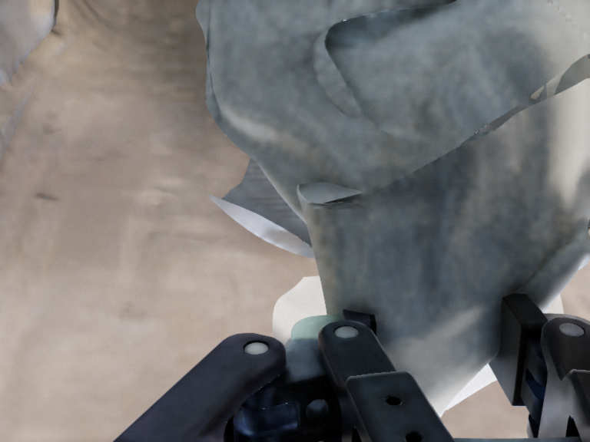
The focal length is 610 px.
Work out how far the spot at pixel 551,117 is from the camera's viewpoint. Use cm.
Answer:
It's 14.5cm away.
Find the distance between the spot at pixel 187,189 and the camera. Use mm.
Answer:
I'd say 347mm.
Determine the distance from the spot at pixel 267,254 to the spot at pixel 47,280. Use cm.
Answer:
I get 10.8cm.
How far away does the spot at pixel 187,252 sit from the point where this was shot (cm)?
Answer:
30.8cm from the camera.
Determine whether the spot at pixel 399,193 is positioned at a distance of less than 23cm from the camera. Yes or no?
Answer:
Yes.
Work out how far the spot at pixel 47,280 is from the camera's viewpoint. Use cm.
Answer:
Approximately 28.7cm.
